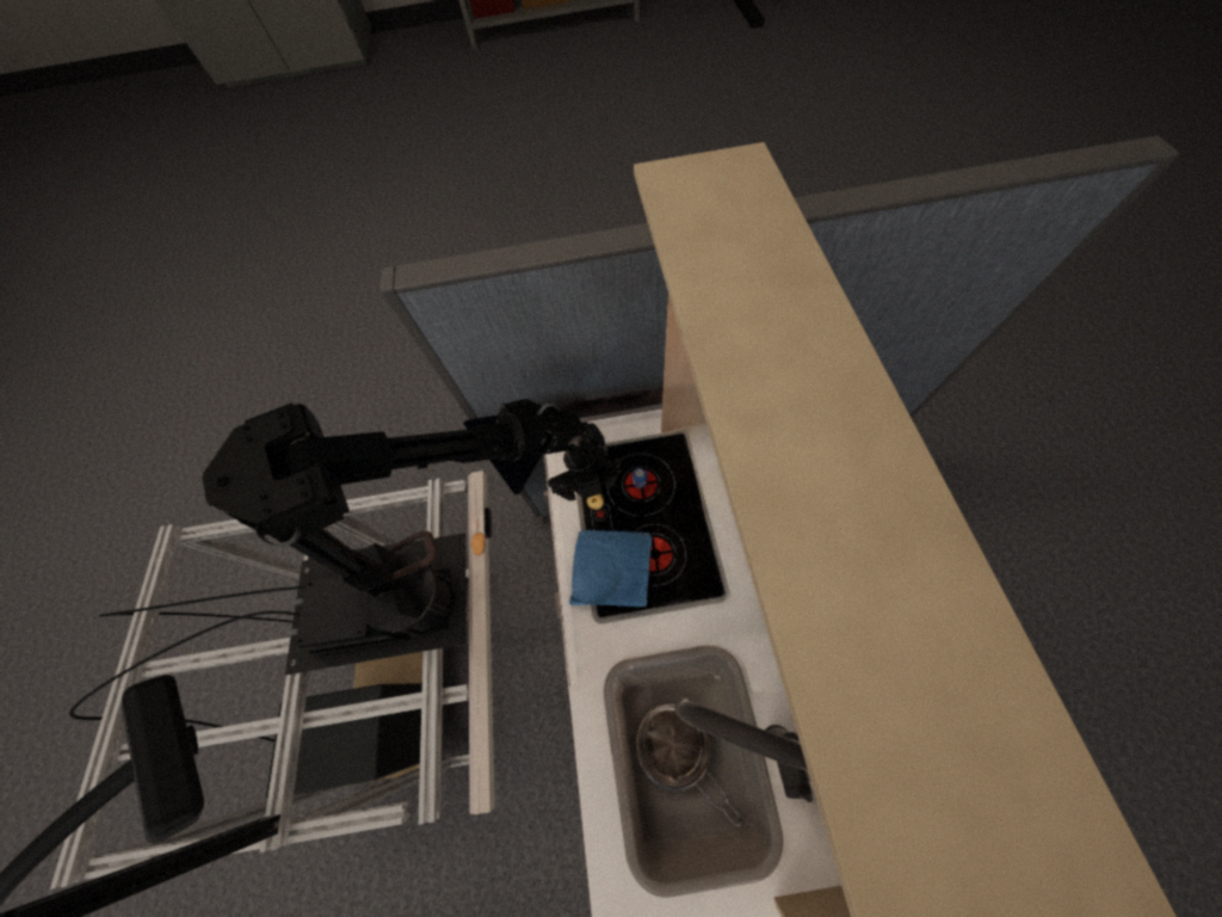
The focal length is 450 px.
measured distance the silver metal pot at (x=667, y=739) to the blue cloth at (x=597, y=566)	251 millimetres.
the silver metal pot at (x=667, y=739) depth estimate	618 millimetres.
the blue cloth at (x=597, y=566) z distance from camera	661 millimetres.
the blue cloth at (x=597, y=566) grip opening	112 millimetres.
